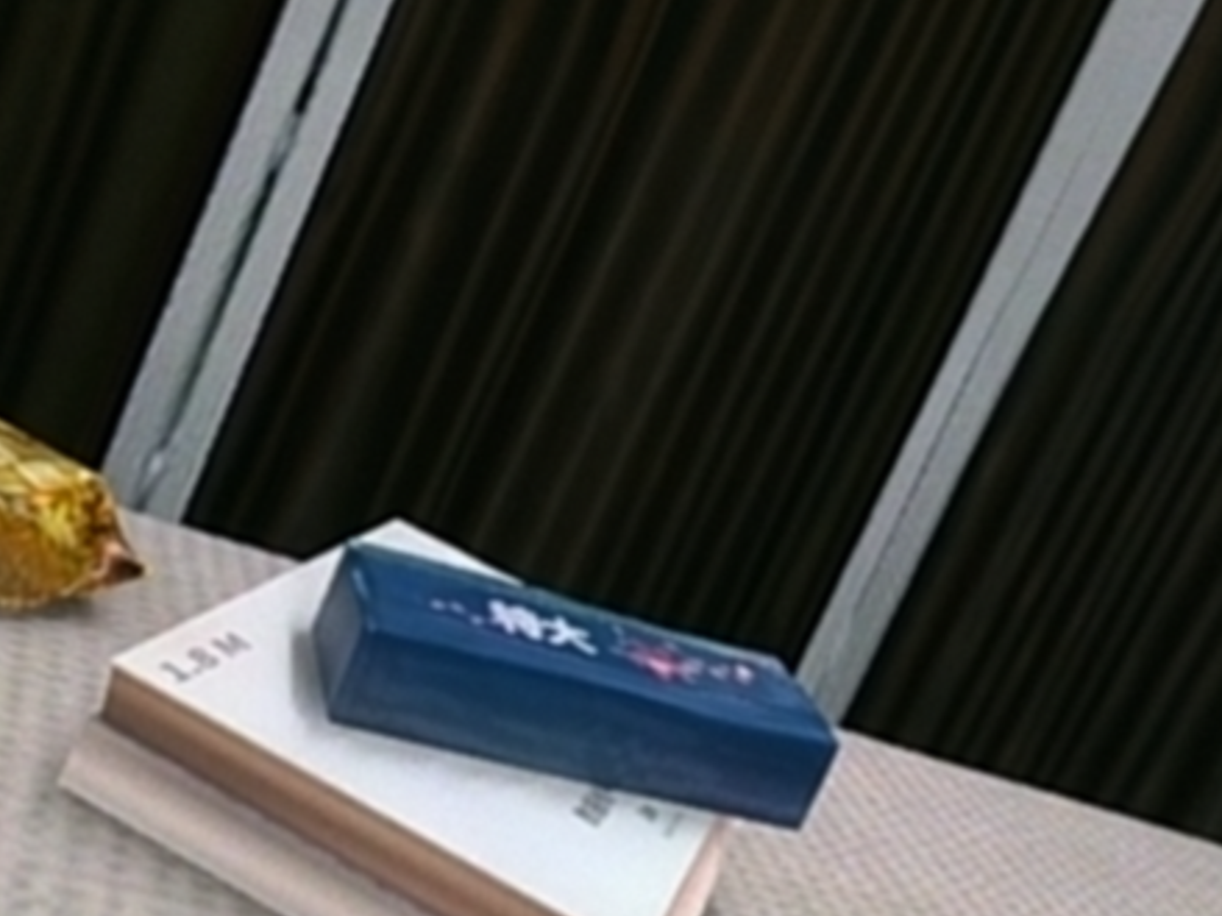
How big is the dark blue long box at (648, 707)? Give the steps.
Actual size ≈ 17.0 cm
Endpoints: (312, 623), (834, 754)
Apparent size = √((834 - 312)² + (754 - 623)²) = 538 px
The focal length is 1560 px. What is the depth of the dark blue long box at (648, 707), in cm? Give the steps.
Depth = focal length × actual size / apparent size = 1560 × 17.0 / 538 = 49.3 cm
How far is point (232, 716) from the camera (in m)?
0.430
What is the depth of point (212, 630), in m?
0.472
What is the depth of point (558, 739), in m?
0.471
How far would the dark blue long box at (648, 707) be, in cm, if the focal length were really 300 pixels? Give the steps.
Depth = focal length × actual size / apparent size = 300 × 17.0 / 538 = 9.5 cm
